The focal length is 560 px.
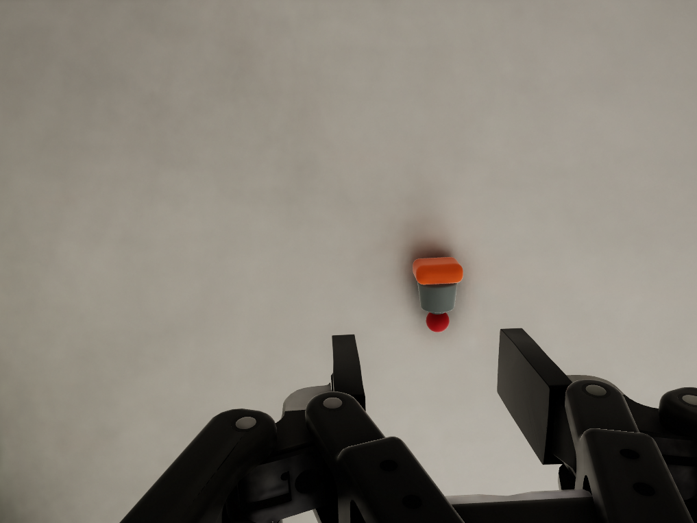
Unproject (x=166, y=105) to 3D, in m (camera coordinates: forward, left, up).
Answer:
(0.218, 0.071, 0.061)

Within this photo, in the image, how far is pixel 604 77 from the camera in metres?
0.218

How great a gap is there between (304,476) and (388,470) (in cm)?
2.9

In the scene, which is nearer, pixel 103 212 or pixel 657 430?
pixel 657 430

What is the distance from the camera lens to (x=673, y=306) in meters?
0.244

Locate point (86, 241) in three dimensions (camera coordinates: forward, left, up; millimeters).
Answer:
(231, 109, 8)

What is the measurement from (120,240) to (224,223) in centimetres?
4.4

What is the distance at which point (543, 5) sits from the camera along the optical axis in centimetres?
21.1

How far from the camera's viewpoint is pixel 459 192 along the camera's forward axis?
22.9 cm

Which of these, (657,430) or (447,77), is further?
(447,77)

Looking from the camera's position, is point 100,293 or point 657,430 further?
point 100,293

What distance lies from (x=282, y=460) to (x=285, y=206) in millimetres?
135

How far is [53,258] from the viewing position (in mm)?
233

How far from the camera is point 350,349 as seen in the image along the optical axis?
0.153m

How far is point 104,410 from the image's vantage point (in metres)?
0.252

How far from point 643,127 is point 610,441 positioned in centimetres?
16.9

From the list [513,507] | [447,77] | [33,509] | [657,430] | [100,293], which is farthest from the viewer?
[33,509]

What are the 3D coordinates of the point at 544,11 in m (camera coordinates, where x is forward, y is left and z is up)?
(0.211, -0.075, 0.095)

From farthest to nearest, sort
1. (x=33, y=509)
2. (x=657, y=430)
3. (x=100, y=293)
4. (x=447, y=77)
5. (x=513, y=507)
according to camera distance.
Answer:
1. (x=33, y=509)
2. (x=100, y=293)
3. (x=447, y=77)
4. (x=657, y=430)
5. (x=513, y=507)

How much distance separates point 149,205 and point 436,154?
119mm

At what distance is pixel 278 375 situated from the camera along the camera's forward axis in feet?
0.816

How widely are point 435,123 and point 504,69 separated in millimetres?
33

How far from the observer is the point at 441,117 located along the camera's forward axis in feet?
0.725
